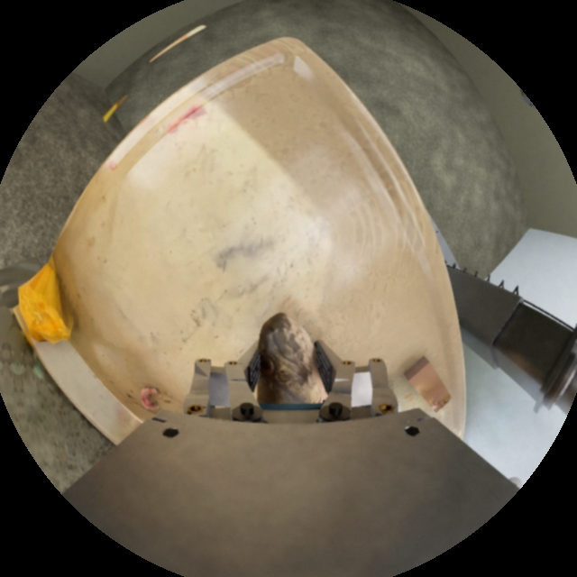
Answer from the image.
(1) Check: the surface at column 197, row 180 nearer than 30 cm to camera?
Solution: yes
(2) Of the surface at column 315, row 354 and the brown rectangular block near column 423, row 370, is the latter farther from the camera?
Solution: yes
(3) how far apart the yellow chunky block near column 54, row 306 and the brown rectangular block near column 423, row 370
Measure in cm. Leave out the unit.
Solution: 54.2
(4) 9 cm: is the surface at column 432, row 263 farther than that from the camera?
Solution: yes
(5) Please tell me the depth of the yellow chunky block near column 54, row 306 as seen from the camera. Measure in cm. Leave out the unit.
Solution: 17.0
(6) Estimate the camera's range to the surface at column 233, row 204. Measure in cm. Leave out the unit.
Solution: 18.7
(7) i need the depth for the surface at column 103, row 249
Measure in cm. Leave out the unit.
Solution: 19.1
